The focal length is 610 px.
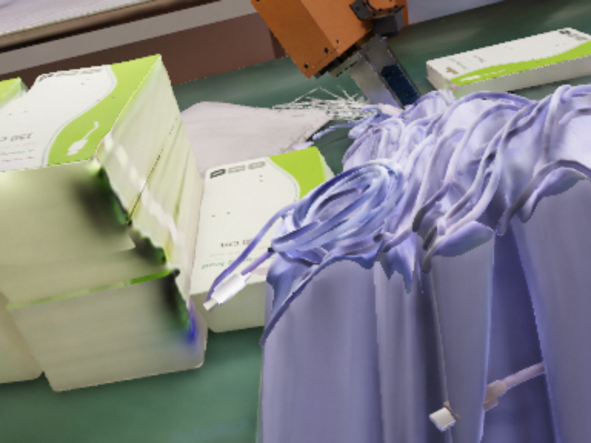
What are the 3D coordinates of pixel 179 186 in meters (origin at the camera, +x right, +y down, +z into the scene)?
(-0.082, -0.024, 0.427)

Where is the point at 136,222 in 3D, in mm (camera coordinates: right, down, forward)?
(-90, 0, 343)

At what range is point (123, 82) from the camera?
0.42m

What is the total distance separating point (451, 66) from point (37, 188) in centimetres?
51.9

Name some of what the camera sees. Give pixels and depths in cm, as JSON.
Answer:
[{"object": "coiled purple cable", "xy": [368, 213], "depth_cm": 30.5}]

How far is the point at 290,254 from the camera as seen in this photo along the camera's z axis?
1.123 ft

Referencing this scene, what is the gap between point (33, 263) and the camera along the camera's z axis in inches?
13.60

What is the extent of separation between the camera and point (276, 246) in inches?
13.02

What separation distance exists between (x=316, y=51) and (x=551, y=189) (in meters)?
0.34

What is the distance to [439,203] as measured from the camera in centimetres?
28.8

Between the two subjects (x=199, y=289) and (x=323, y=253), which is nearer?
(x=323, y=253)

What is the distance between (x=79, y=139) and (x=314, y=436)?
0.666 feet

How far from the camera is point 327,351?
289 millimetres

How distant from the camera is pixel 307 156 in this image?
519 millimetres

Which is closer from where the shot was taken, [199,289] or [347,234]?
[347,234]

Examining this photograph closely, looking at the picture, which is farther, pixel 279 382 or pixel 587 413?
pixel 279 382

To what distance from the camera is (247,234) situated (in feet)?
1.43

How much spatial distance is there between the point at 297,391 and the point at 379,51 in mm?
432
